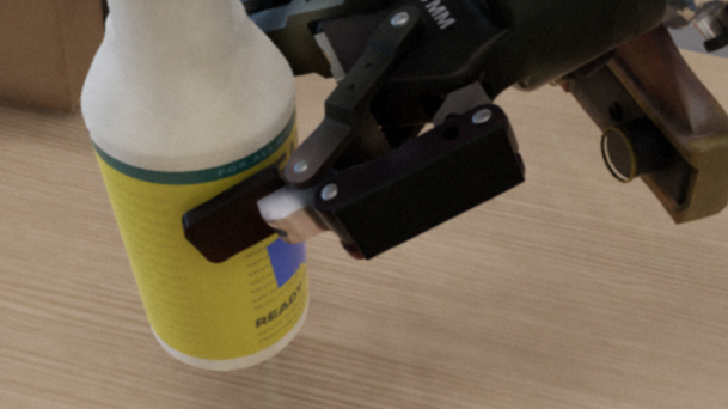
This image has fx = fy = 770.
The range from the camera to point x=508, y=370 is 16.0 inches.
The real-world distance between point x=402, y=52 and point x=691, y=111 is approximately 4.2 inches.
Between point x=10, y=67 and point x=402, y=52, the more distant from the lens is point x=10, y=67.
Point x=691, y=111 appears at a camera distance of 10.7 inches.
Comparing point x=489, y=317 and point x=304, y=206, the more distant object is point x=489, y=317.
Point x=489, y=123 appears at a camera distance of 8.4 inches.
